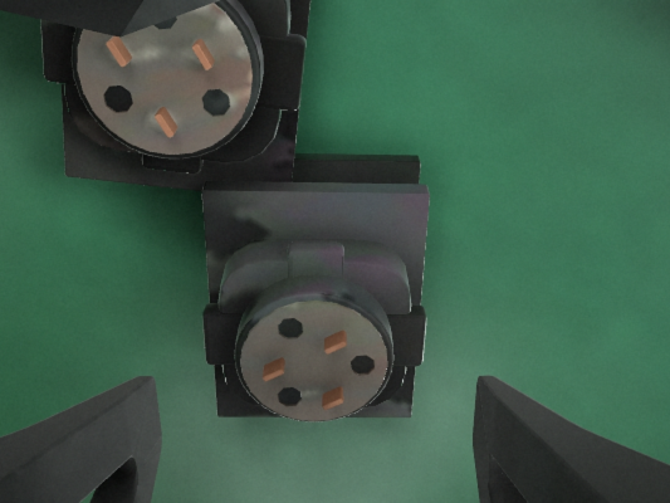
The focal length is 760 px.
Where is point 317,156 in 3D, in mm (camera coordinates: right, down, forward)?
(-3, -19, 152)

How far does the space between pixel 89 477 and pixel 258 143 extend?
0.191 ft

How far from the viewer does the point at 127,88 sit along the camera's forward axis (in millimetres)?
116

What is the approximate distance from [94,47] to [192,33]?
0.015 m

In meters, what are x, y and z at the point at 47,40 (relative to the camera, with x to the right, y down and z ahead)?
(-0.045, -0.033, 0.119)

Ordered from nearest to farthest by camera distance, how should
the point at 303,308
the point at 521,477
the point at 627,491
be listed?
the point at 627,491 → the point at 521,477 → the point at 303,308

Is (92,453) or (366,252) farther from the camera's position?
(366,252)

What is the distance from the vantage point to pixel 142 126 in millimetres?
118

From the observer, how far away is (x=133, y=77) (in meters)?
0.115

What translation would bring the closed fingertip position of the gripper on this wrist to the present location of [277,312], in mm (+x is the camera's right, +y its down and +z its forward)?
(-7, -16, -1)

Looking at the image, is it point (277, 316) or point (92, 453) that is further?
point (277, 316)

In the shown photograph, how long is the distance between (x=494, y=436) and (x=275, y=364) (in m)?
0.041

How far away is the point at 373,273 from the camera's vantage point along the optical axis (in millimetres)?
135

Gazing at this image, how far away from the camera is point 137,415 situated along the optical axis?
0.118 m

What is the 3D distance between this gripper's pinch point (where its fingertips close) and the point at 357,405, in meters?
0.011

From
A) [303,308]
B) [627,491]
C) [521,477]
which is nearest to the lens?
[627,491]

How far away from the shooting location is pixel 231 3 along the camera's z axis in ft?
0.370

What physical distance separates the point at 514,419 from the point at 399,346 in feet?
0.143

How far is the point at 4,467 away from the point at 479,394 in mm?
73

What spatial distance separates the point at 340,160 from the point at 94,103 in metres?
0.051

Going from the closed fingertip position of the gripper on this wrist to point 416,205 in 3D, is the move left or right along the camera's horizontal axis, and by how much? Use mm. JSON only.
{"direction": "right", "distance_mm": 18}

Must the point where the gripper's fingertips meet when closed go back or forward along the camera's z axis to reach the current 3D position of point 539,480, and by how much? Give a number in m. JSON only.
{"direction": "back", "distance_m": 0.041}

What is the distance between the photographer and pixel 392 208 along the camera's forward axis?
0.138 metres

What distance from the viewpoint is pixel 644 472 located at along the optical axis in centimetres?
7.7

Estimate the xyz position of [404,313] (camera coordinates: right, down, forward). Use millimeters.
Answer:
(13, 11, 139)

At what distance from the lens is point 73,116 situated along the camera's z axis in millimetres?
125

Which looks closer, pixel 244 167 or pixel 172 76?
pixel 172 76
